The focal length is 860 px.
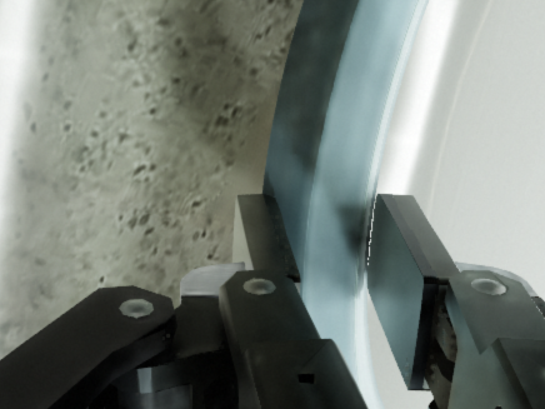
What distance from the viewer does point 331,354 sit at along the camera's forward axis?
4.04 inches

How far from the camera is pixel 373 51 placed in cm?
15.7

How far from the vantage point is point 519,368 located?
10.3cm

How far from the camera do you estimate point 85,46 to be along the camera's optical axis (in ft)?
0.787

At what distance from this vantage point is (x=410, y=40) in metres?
0.167

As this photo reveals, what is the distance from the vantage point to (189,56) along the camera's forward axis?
0.273m

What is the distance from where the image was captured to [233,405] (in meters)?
0.125

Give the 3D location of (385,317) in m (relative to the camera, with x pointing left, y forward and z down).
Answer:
(-0.021, 0.162, 0.021)

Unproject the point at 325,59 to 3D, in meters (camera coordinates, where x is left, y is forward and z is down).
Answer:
(-0.009, 0.157, -0.026)

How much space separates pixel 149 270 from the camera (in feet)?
0.939

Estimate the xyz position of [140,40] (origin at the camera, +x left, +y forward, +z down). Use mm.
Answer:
(40, 255, -49)

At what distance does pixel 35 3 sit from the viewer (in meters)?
0.223
